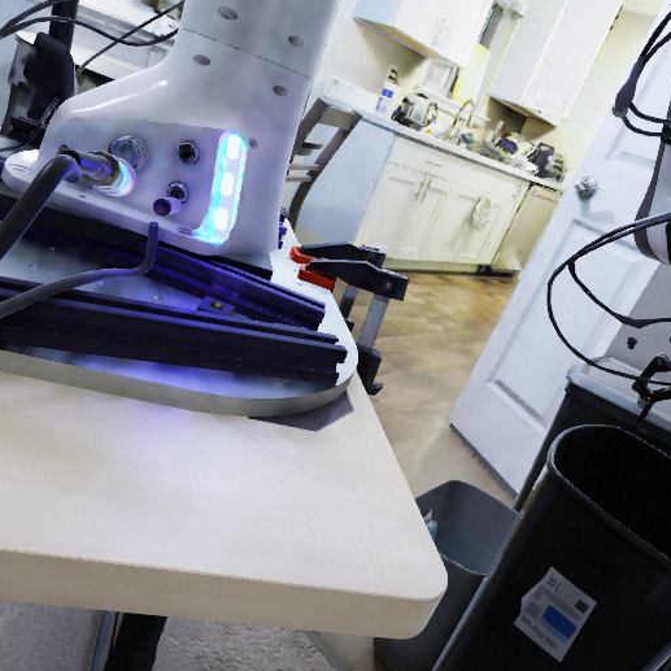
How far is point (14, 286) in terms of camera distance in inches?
11.20

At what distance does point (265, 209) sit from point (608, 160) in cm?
156.3

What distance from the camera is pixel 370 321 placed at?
1.917 ft

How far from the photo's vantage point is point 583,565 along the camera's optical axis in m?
0.71

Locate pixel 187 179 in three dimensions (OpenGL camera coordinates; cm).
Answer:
(-11.0, 11.6, -41.9)

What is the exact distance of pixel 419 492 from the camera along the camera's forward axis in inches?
66.81

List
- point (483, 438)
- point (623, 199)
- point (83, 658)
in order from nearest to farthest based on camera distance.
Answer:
point (83, 658) → point (623, 199) → point (483, 438)

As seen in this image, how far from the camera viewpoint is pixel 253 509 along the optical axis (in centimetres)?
25.8

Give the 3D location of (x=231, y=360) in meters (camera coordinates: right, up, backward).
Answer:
(-0.061, -0.014, -0.333)

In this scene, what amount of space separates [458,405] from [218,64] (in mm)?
1813

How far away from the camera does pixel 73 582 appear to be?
206 millimetres

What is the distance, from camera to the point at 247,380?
13.18 inches

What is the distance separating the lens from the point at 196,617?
225 mm

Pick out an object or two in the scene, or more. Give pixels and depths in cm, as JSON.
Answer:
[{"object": "black trash can", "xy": [585, 544], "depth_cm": 70.9}, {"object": "dining chair", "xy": [321, 112], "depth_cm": 177.9}]

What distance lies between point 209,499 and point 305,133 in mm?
1716

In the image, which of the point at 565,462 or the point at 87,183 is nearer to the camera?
the point at 87,183

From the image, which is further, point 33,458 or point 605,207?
point 605,207

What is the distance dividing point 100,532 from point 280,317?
23.0 cm
